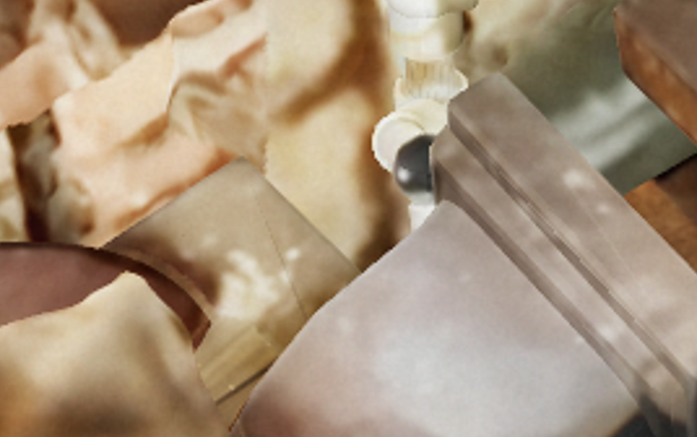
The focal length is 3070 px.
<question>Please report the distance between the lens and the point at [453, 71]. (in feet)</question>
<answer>4.5 feet</answer>
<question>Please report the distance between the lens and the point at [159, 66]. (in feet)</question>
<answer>4.2 feet</answer>
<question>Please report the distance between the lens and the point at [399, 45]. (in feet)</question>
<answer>4.5 feet</answer>
